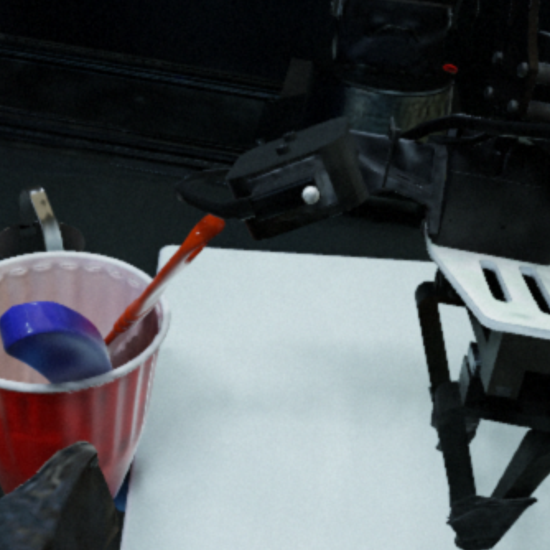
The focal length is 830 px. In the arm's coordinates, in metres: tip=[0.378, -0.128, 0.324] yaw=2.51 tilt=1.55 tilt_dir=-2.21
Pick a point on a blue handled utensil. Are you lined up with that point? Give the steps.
Blue handled utensil: at (40, 328)
Spot straight below the gripper: below the picture
Error right in the picture ≈ -0.096 m
Error up in the picture ≈ 0.154 m
Picture right, in the arm's axes = (cos(yaw), sin(yaw)) = (cos(2.51), sin(2.51)) = (-0.807, 0.590)
Picture up, in the arm's axes = (-sin(yaw), cos(yaw)) = (-0.590, -0.807)
Move = error right × picture right + error up × picture up = -0.096 × (-0.807, 0.590) + 0.154 × (-0.590, -0.807) = (-0.013, -0.181) m
Goal = tip + move = (0.378, -0.128) + (-0.013, -0.181) = (0.365, -0.309) m
Distance to move = √((-0.013)² + (-0.181)²) = 0.181 m
Lined up (within 0.02 m)? 0.181 ≥ 0.02, so no
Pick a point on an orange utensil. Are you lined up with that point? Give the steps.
Orange utensil: at (173, 267)
Spot straight below the gripper: below the picture
Error right in the picture ≈ -0.056 m
Error up in the picture ≈ 0.190 m
Picture right, in the arm's axes = (cos(yaw), sin(yaw)) = (cos(2.51), sin(2.51)) = (-0.807, 0.590)
Picture up, in the arm's axes = (-sin(yaw), cos(yaw)) = (-0.590, -0.807)
Move = error right × picture right + error up × picture up = -0.056 × (-0.807, 0.590) + 0.190 × (-0.590, -0.807) = (-0.067, -0.186) m
Goal = tip + move = (0.378, -0.128) + (-0.067, -0.186) = (0.311, -0.314) m
Distance to move = √((-0.067)² + (-0.186)²) = 0.198 m
Lined up (within 0.02 m)? 0.198 ≥ 0.02, so no
